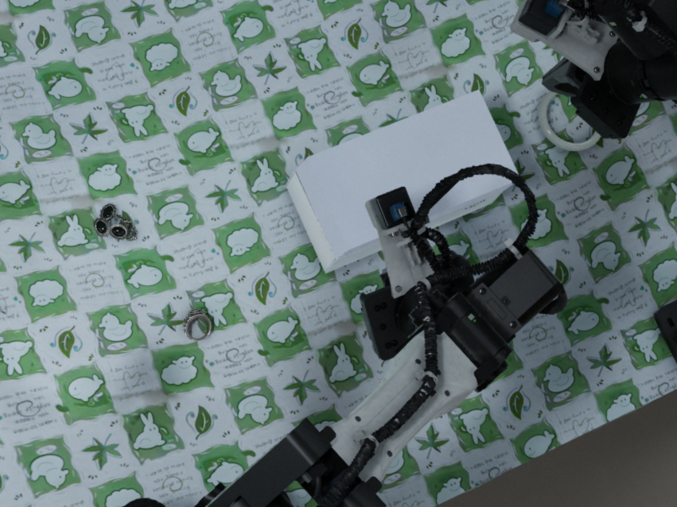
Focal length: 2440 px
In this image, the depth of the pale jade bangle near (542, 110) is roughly 2.43 m.
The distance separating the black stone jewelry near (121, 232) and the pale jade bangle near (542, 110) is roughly 0.45 m.
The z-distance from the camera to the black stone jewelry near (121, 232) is 2.29 m.
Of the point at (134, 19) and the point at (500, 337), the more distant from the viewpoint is the point at (134, 19).
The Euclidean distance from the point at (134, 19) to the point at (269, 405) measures 0.40 m.
